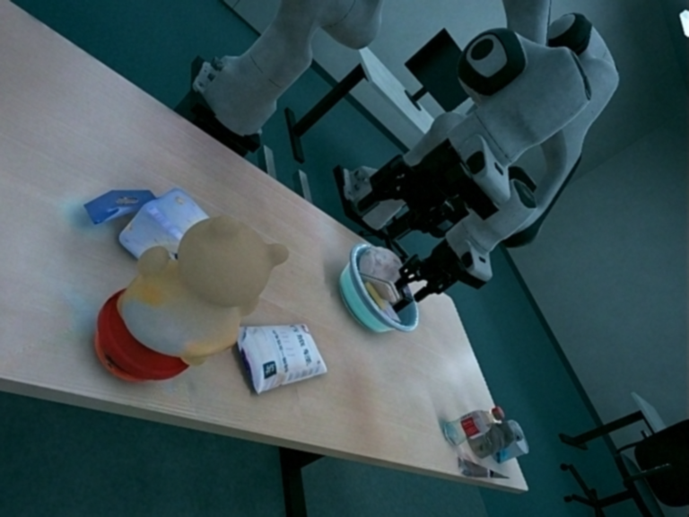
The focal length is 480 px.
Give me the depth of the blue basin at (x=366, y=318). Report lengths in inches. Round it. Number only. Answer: 40
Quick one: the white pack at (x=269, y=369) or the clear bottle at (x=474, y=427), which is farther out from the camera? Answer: clear bottle
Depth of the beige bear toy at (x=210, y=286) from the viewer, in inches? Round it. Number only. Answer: 18
